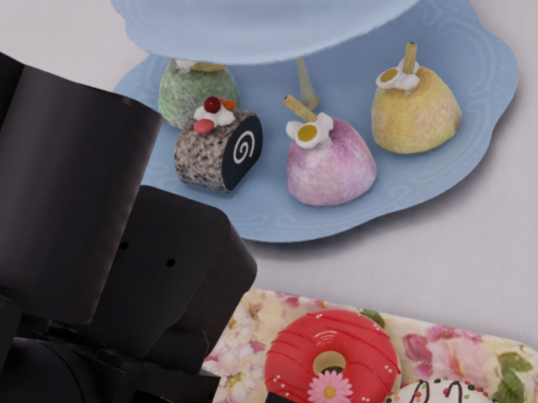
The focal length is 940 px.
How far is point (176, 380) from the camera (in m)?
0.298
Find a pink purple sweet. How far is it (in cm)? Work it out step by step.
Position in the image: (318, 171)
Edge pixels: (288, 150), (367, 147)
Span in pixels = √((367 - 288)² + (150 - 147)²) = 79 px
Real span ≈ 4.7 cm
Depth = focal length · real span / span in pixels = 940 · 4.7 / 79 = 55.9 cm
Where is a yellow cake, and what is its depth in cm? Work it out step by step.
Position in the image: (419, 105)
Edge pixels: (382, 73), (435, 147)
Span in pixels = √((435 - 382)² + (147 - 73)²) = 91 px
Real span ≈ 5.5 cm
Depth = focal length · real span / span in pixels = 940 · 5.5 / 91 = 56.8 cm
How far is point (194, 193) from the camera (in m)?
0.574
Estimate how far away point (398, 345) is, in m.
0.477
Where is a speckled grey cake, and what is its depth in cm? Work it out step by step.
Position in the image: (213, 160)
Edge pixels: (208, 189), (230, 99)
Span in pixels = √((230 - 208)² + (189 - 99)²) = 93 px
Real span ≈ 5.6 cm
Depth = focal length · real span / span in pixels = 940 · 5.6 / 93 = 56.6 cm
